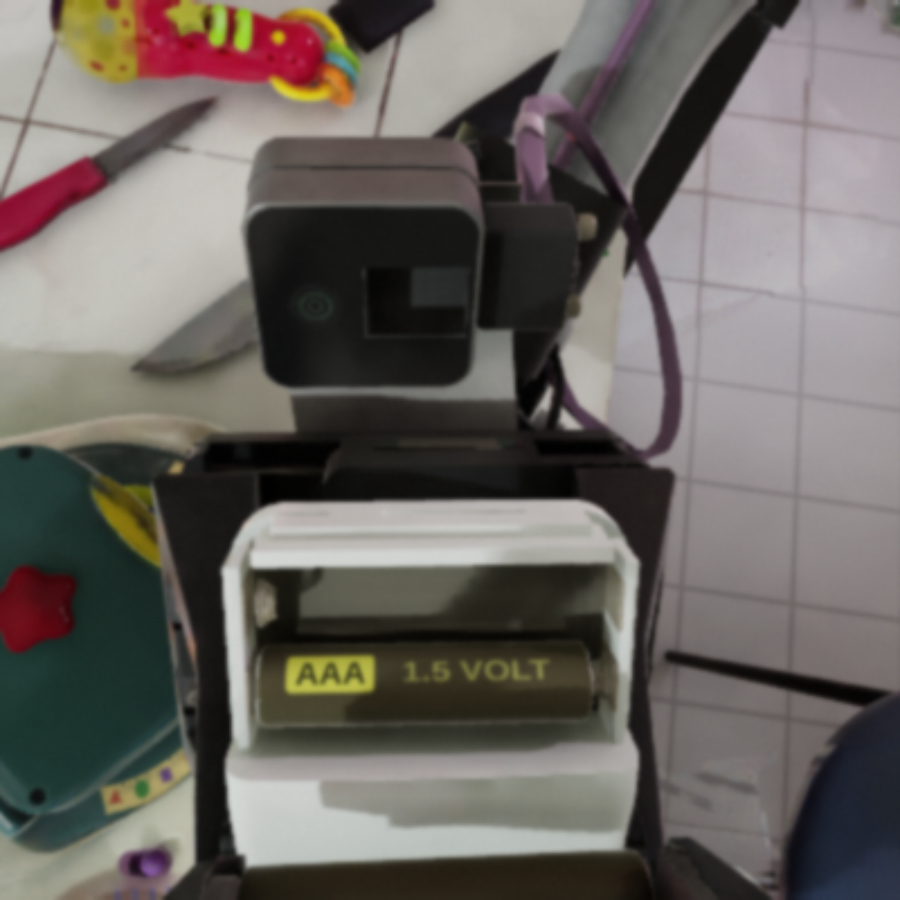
### The dark aaa battery at x=457, y=694 relative to the end effector axis, up/down, as seen from the wrist camera?
up: 1.2 cm

### how much further does the gripper need to advance to be level with the large black handled knife at x=235, y=322
39.7 cm

### Report the distance the dark aaa battery at x=457, y=694 lies ahead of the fingertips along the gripper's heading.
2.0 cm

### How far across, left or right, is the large black handled knife at x=235, y=322 from the jaws?
left: 9.5 cm

